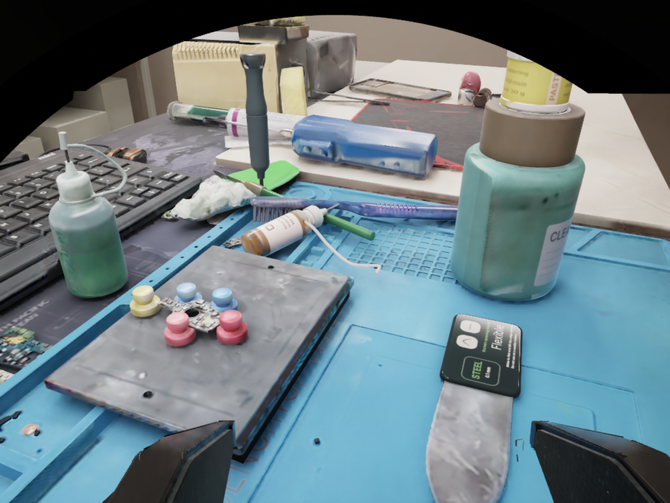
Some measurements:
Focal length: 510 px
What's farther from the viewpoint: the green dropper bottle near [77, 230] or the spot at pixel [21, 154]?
The spot at pixel [21, 154].
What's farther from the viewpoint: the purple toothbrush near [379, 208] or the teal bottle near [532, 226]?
The purple toothbrush.
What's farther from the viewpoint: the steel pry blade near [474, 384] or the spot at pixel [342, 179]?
The spot at pixel [342, 179].
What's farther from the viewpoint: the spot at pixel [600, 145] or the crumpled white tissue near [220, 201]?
The spot at pixel [600, 145].
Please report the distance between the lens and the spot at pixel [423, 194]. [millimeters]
Roughly 418 mm.
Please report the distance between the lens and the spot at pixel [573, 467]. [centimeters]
Roughly 8.7 cm.
